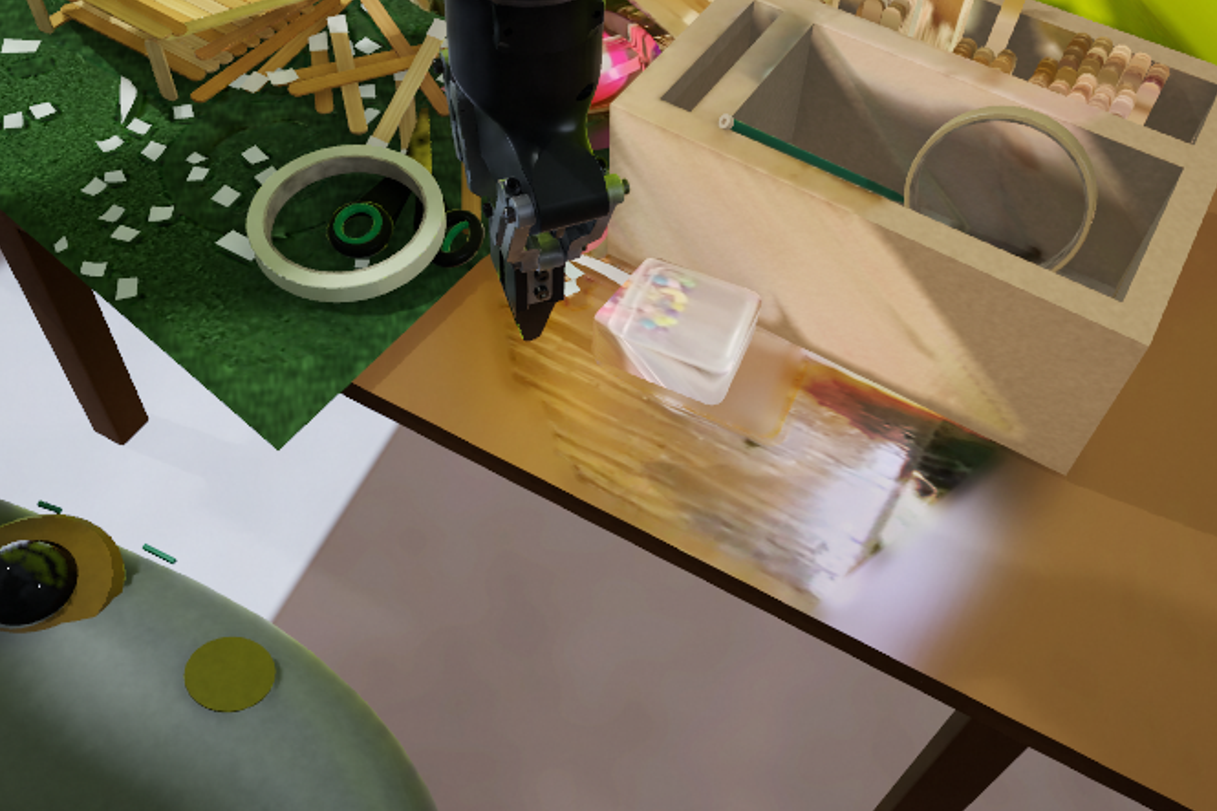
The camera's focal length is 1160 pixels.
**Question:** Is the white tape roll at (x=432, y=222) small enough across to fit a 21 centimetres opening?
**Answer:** Yes

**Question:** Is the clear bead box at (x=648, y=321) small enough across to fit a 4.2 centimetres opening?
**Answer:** No

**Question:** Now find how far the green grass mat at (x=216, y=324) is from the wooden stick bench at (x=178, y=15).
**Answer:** 23.5 centimetres

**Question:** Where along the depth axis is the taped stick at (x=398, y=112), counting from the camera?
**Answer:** 64.0 centimetres

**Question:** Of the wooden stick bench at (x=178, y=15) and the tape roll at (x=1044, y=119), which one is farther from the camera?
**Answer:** The wooden stick bench

